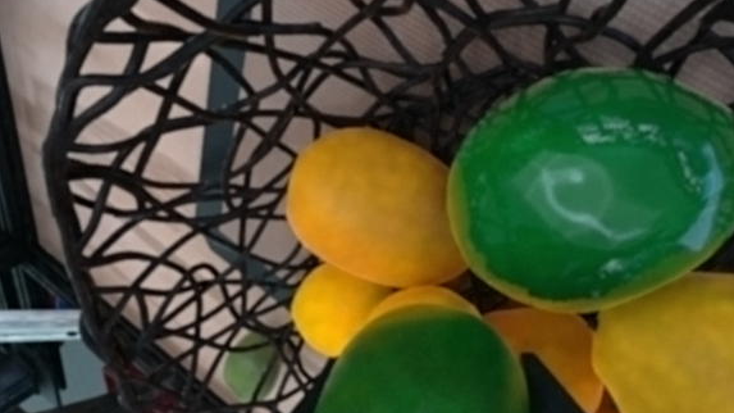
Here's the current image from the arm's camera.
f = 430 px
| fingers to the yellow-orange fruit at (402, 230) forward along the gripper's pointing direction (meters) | 0.035 |
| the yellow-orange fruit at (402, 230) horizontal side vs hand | left |
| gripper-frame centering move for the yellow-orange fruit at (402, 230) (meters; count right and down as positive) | (-0.010, -0.029) |
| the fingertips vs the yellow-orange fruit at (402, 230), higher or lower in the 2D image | lower |
